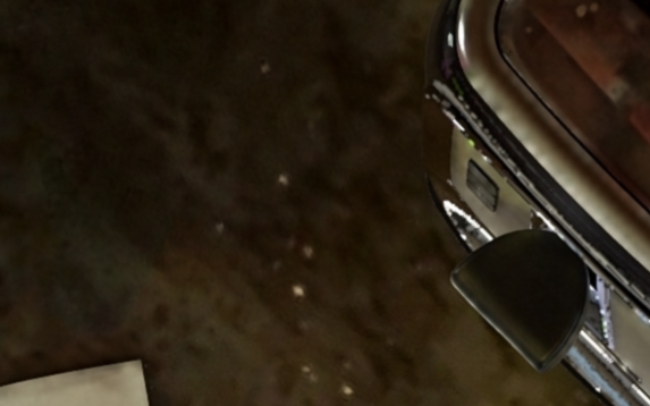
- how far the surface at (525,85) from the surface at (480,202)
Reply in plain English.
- Just about 10.5 centimetres.
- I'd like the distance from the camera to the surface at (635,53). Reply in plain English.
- Depth: 73.5 centimetres.
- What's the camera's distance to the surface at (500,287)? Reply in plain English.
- Somewhere near 77.2 centimetres.
